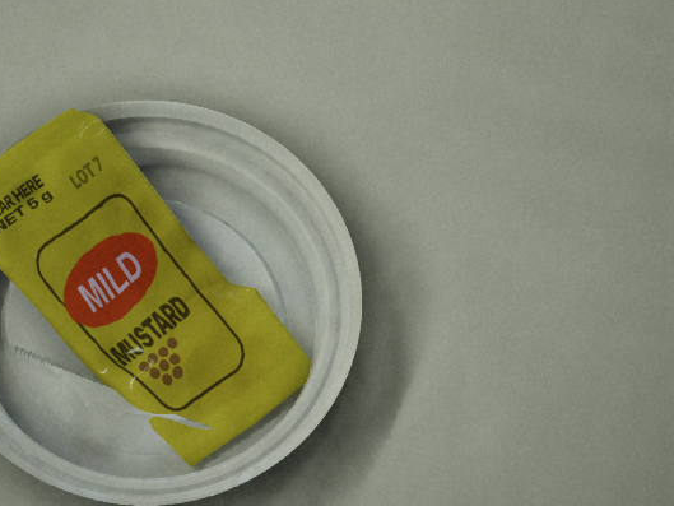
Tell me if the yellow packet at (186, 339) would slide into a 9 cm opening without touching the sides. -> yes
camera to the yellow packet at (186, 339) distance pls
Answer in centimeters. -> 70.3 cm
